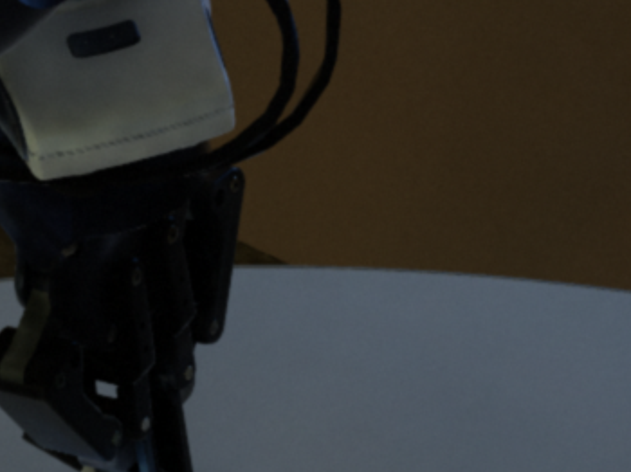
Prompt: dist point x=552, y=217 to point x=471, y=145 (meters)?
Response: 0.06 m

Prompt: How much farther off is point x=556, y=375 than point x=87, y=242 (meters)?
Response: by 0.30 m

Prompt: how far point x=352, y=123 from point x=83, y=381
Answer in meters.
Response: 1.39 m

